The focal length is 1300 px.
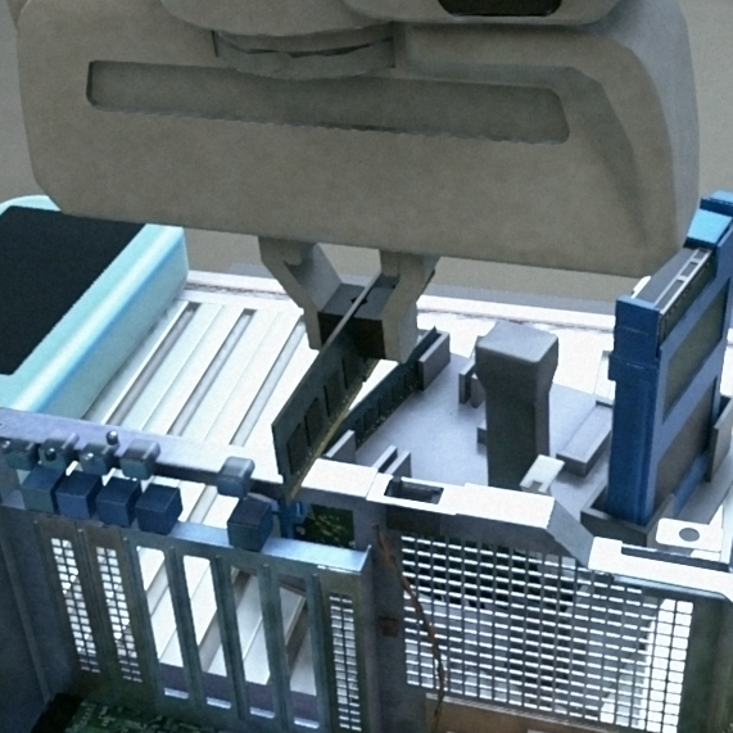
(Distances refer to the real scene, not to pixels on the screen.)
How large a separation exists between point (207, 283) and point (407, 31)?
602 millimetres

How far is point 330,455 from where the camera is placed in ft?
2.321

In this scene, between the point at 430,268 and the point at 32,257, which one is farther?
the point at 32,257

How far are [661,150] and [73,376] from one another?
51.1cm

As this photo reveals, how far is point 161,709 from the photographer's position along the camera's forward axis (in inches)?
22.76

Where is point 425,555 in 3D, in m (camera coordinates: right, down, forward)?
(0.022, 0.071, 0.496)

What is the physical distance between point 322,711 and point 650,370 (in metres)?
0.205

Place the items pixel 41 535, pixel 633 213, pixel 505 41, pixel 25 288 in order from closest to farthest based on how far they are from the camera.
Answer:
pixel 505 41 → pixel 633 213 → pixel 41 535 → pixel 25 288

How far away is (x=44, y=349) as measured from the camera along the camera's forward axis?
768 mm

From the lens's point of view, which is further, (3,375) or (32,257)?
(32,257)

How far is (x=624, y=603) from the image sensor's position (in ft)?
1.576

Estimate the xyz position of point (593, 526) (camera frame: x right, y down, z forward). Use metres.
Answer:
(0.111, 0.079, 0.642)

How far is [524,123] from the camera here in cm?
33.5

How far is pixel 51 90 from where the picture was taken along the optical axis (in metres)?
0.382

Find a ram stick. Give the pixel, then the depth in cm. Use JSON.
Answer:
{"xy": [324, 388], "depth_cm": 39.0}

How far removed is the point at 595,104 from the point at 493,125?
31 mm

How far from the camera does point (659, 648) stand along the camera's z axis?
624 millimetres

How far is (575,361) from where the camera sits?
2.672 ft
